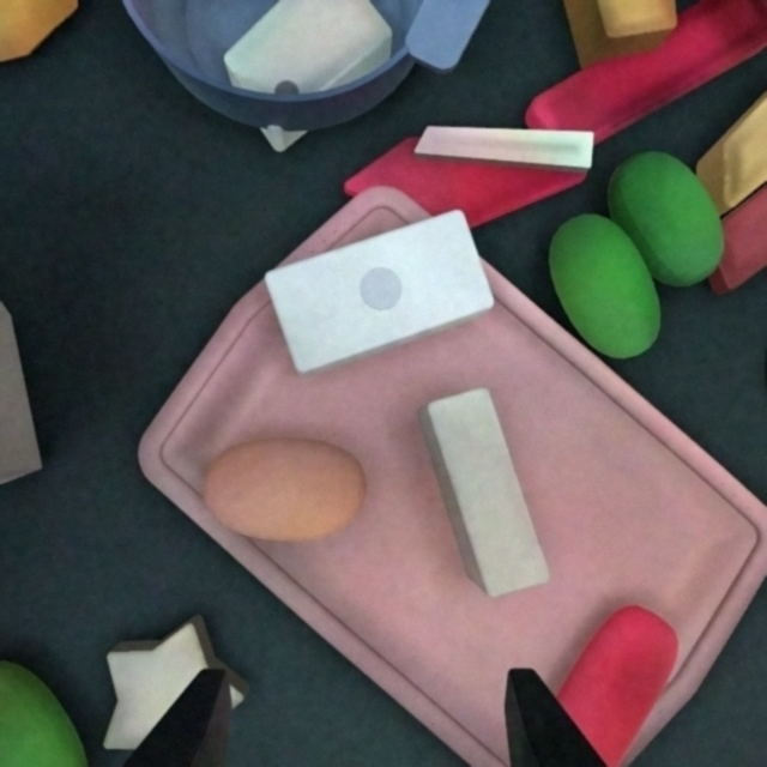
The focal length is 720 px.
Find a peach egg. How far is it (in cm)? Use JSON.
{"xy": [239, 491], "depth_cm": 24.8}
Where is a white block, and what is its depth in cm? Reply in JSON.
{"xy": [385, 299], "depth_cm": 26.3}
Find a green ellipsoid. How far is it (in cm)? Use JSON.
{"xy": [602, 285], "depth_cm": 27.1}
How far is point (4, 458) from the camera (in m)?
0.221
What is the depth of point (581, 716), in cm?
25.7
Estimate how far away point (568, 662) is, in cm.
27.8
